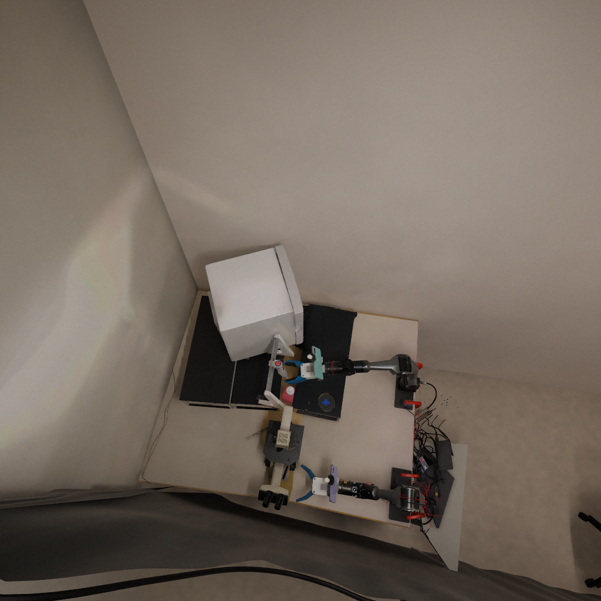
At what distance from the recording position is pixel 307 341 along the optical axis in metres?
2.154

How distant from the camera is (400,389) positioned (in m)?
2.180

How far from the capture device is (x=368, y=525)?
8.487 feet

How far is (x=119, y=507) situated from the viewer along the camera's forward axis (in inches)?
52.98

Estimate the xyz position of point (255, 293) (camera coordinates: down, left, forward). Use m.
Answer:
(-0.030, 0.197, 1.748)

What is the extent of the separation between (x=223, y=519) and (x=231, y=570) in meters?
0.857

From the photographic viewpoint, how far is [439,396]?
293.8cm

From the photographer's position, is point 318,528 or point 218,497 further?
point 218,497

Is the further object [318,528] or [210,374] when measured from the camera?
[318,528]

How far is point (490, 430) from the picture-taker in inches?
112.00

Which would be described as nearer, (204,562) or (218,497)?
(204,562)

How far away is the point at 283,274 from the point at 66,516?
1151mm

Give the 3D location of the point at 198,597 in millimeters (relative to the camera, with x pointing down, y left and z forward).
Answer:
(1799, 616, 2414)

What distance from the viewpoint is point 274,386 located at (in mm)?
2047

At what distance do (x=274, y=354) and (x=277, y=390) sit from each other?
28.6 cm

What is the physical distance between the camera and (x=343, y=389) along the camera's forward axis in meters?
2.048
